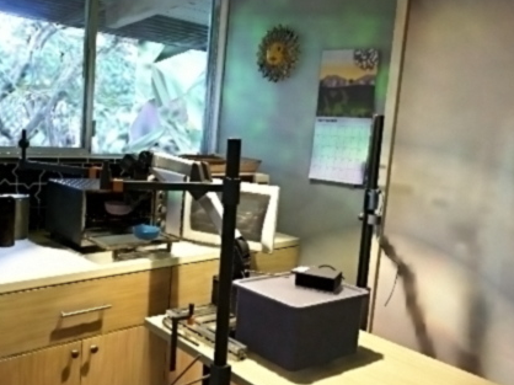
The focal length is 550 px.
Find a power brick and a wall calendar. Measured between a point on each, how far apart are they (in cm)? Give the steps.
Power brick: pixel (325, 278), depth ≈ 171.6 cm
Wall calendar: pixel (347, 91), depth ≈ 253.5 cm
Difference in the image plane ≈ 78.8 cm
Depth difference = 253.5 - 171.6 = 81.9 cm
Distance = sqrt(difference in the image plane^2 + depth difference^2) = sqrt(78.8^2 + 81.9^2) = 113.7 cm
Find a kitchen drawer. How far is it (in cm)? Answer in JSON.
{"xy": [28, 317], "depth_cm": 182.6}
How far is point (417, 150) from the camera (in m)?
2.32
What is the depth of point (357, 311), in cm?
172.9
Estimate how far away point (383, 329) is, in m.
2.47
